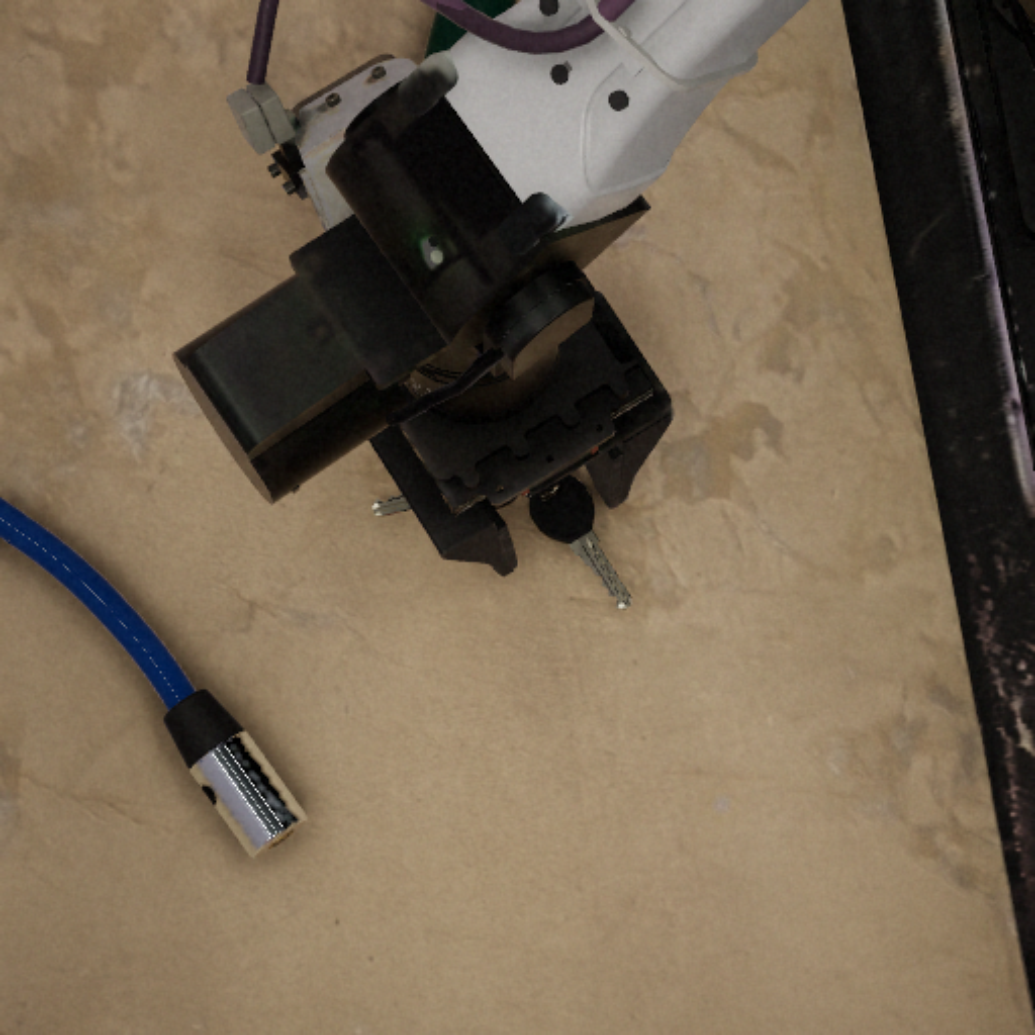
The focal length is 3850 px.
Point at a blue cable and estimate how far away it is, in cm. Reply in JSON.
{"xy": [249, 787], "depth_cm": 136.3}
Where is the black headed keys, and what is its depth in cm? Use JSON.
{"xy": [575, 502], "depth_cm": 139.9}
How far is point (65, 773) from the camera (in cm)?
139.0
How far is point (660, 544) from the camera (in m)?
1.403
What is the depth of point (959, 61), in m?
1.431
